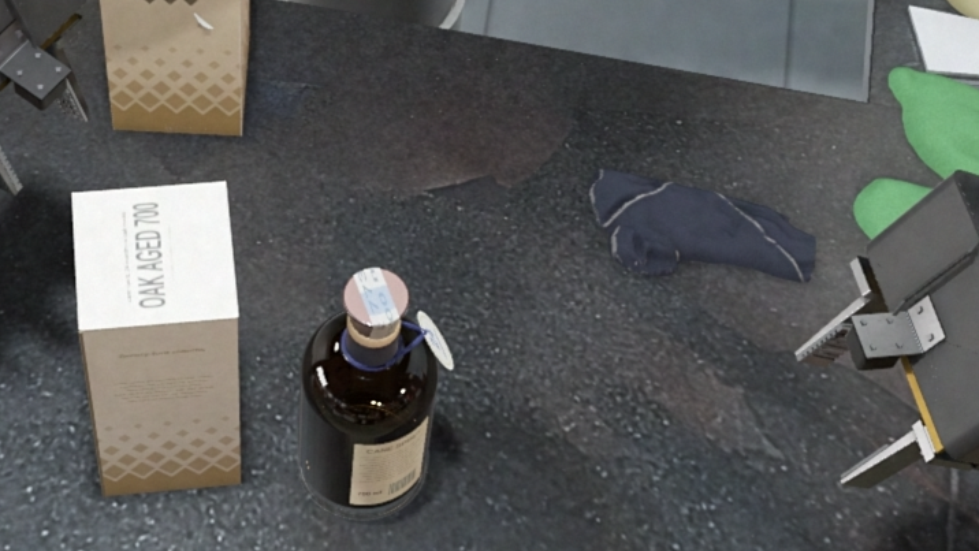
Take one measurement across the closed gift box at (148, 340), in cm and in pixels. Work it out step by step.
Actual size: about 9.8 cm
Edges: (80, 345), (237, 334)
Size in the image = sqrt((237 - 80)^2 + (345 - 334)^2) = 157 px
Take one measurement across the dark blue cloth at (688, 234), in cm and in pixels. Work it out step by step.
Actual size: about 17.2 cm
Edges: (593, 215), (813, 260)
Size in the image = sqrt((813 - 593)^2 + (260 - 215)^2) = 225 px
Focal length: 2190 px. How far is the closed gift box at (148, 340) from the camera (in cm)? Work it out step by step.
Distance from the camera = focal length * actual size / size in the image = 2190 * 9.8 / 157 = 136.7 cm
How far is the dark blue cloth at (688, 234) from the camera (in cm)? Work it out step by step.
Distance from the camera = focal length * actual size / size in the image = 2190 * 17.2 / 225 = 167.4 cm
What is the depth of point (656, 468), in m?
1.594
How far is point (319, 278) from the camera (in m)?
1.665
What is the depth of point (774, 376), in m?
1.641
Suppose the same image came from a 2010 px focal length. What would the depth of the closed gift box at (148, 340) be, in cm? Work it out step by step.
Distance from the camera = focal length * actual size / size in the image = 2010 * 9.8 / 157 = 125.5 cm
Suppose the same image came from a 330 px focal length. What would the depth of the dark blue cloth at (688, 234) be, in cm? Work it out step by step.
Distance from the camera = focal length * actual size / size in the image = 330 * 17.2 / 225 = 25.2 cm
